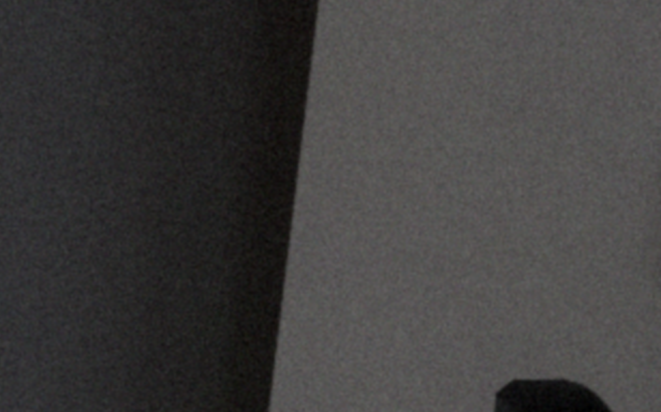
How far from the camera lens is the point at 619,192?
228mm

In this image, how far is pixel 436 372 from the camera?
251mm

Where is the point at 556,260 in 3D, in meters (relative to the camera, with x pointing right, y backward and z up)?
(0.032, -0.235, -0.008)

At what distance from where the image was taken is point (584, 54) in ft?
0.740

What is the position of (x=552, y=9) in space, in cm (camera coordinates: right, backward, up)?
(3.0, -22.6, 2.7)

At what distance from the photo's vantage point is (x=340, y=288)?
0.256 metres

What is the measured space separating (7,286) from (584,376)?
10.3 cm

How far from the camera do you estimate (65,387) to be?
303 mm

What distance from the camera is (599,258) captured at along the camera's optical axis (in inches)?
9.13

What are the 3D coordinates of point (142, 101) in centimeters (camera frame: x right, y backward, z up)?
(-3.5, -30.5, 1.9)

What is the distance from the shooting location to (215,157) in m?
0.331

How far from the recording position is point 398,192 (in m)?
0.246

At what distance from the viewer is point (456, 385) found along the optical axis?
249 mm
